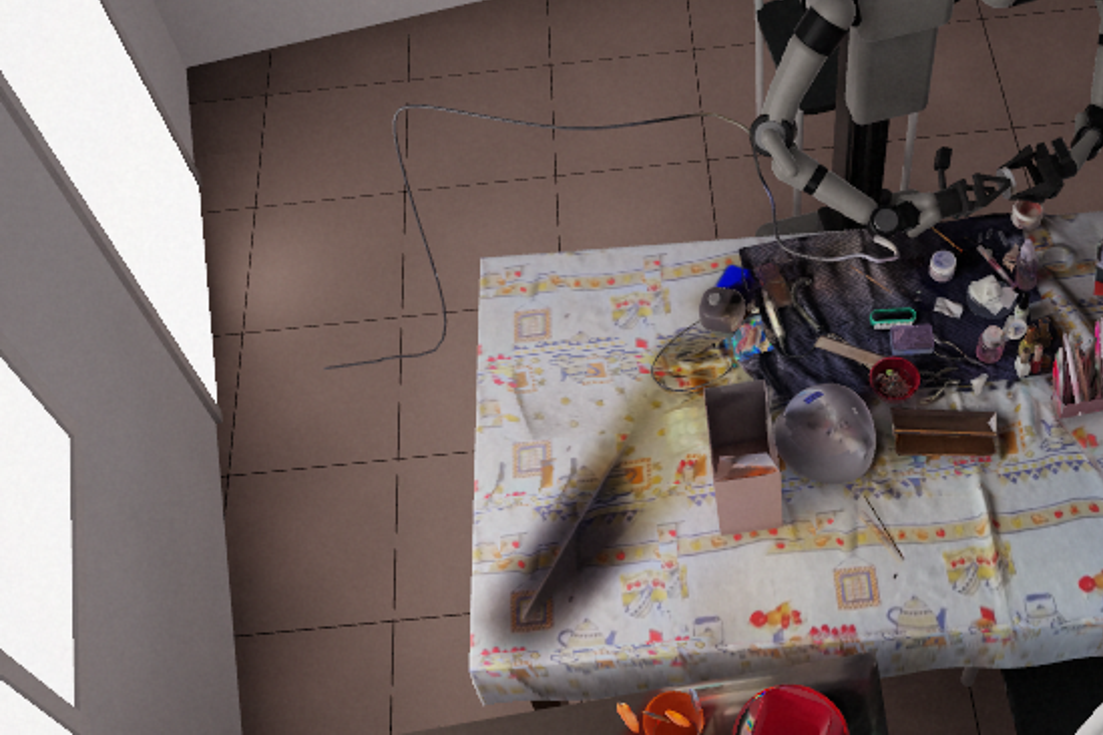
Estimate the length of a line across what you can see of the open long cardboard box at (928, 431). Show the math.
Actual size: about 20.8 cm
Opposite edges: (892, 431), (996, 431)
Apparent size = 996 - 892 = 104 px
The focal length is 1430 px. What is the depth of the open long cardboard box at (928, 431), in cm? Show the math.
Depth = focal length * actual size / apparent size = 1430 * 20.8 / 104 = 286.0 cm
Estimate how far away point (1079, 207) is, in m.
4.01
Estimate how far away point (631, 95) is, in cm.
437.2
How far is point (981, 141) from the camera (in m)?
4.17
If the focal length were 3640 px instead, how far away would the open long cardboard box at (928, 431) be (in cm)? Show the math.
Depth = focal length * actual size / apparent size = 3640 * 20.8 / 104 = 728.0 cm
